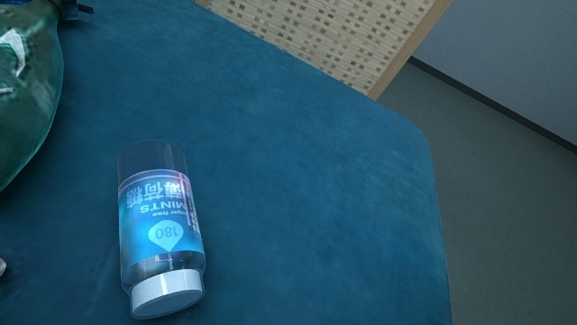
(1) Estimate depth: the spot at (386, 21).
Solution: 0.606 m
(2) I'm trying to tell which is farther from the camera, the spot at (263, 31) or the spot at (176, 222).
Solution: The spot at (263, 31)
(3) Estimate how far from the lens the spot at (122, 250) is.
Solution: 0.174 m
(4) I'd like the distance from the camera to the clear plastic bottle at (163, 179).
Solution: 0.198 m
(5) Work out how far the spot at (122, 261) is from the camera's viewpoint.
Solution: 0.171 m
